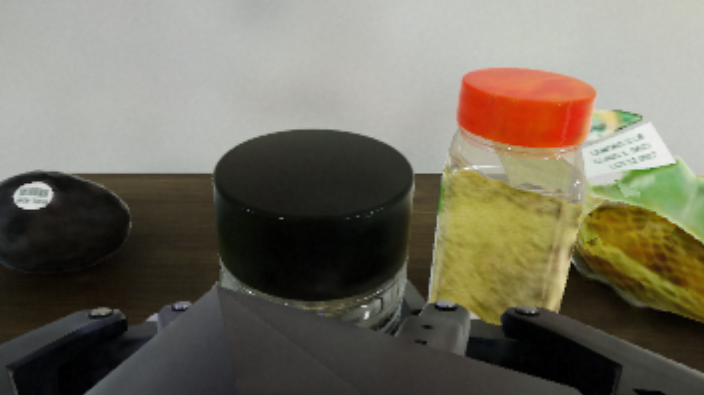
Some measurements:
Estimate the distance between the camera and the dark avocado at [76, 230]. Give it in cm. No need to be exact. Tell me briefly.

Approximately 30 cm.

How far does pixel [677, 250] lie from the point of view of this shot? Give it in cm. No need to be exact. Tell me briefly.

About 31 cm from the camera.

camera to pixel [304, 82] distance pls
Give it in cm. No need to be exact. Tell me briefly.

It's 54 cm away.

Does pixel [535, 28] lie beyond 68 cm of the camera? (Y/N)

N.

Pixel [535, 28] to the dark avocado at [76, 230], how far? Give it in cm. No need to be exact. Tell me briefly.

Somewhere around 47 cm.

